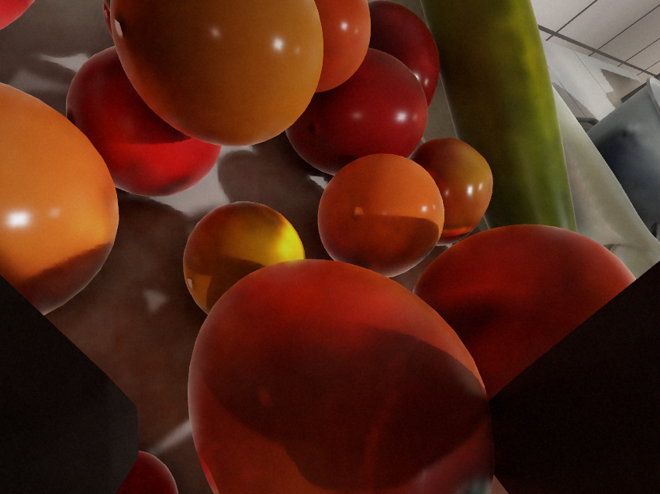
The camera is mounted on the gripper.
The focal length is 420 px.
How far to the side of the end effector does the tomato near (367, 204) lie? Give it in mm. -> right: 29 millimetres
Work out how the tool tip must move in its own frame to touch the spot at (202, 89). Give it in mm. -> left: 26 millimetres, up: 78 millimetres and forward: 20 millimetres
whats the distance gripper tips -> the spot at (308, 135)
Give it in mm. -> 162 millimetres
Find the gripper-frame vertical offset from the pointing axis to the tomato near (367, 204). Give it in mm. -> up: 51 millimetres
